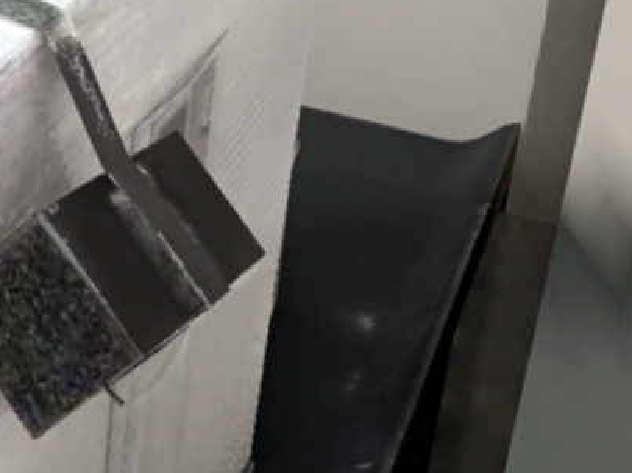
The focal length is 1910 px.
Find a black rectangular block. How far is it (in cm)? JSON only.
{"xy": [44, 302], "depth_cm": 59.5}
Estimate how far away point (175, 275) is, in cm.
62.4
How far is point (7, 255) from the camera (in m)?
0.596
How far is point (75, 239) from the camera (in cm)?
59.3
